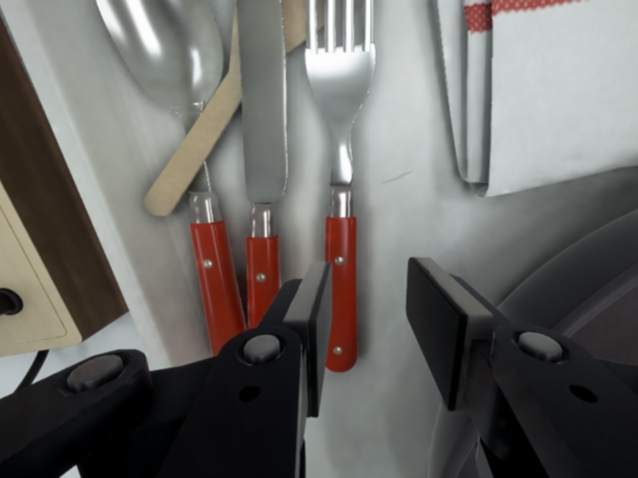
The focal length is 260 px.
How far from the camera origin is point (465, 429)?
0.085m

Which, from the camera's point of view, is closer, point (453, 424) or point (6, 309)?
point (453, 424)

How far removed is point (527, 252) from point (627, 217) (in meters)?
0.038

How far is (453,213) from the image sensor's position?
120 mm

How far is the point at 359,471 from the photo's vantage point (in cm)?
17.0

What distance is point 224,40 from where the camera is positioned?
0.113m

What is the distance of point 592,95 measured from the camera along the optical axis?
0.084 m

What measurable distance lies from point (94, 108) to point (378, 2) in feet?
0.394

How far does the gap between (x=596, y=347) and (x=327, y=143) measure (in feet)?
0.585

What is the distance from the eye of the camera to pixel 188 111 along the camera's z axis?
0.385ft

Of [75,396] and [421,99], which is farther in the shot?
[421,99]

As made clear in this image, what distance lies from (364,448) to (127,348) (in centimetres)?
15.8

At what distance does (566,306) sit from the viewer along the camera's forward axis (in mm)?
73

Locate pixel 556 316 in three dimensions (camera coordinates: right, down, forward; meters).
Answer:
(0.075, 0.024, 0.074)

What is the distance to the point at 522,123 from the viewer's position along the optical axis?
0.089 meters

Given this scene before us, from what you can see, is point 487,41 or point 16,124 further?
point 16,124

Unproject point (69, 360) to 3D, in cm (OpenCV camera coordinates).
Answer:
(-14.7, 7.3, 17.4)

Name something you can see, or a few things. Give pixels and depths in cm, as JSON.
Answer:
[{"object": "knife", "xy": [267, 147], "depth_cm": 11.5}, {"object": "wooden utensil", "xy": [203, 139], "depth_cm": 11.7}, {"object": "fork", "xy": [343, 82], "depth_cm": 10.9}]
